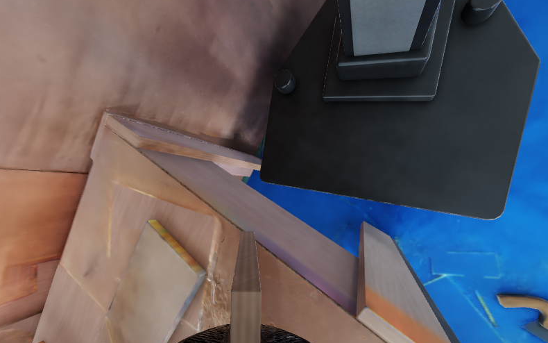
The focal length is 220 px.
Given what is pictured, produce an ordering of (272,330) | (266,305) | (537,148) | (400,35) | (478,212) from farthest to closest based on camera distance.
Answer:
(537,148) → (478,212) → (400,35) → (266,305) → (272,330)

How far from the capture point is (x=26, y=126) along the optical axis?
327 millimetres

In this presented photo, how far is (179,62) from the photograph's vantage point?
0.521m

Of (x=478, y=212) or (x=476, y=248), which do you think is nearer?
(x=478, y=212)

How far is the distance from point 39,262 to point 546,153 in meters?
1.366

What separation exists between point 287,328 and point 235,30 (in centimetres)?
68.3

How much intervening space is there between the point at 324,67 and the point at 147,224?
2.019 ft

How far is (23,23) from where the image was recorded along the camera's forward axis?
11.36 inches

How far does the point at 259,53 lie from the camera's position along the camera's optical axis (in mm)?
754

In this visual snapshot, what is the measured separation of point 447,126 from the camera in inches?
22.79

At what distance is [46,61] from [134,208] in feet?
0.855

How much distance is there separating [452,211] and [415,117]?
0.235 m

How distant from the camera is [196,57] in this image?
55.6 centimetres

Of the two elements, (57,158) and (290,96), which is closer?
(57,158)

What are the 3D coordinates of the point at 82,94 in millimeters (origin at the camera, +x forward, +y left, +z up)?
(379, 350, 137)

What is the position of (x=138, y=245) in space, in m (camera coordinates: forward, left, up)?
(0.332, 0.226, -0.122)

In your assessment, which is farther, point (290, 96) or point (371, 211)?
point (371, 211)

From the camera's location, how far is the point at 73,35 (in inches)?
13.35

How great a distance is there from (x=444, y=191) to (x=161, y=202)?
612 mm

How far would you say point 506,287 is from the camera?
0.747 meters

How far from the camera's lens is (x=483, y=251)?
77.4 cm

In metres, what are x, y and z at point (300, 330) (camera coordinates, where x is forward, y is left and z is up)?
(0.253, -0.027, -0.188)

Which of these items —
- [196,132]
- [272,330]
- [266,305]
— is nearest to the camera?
[272,330]
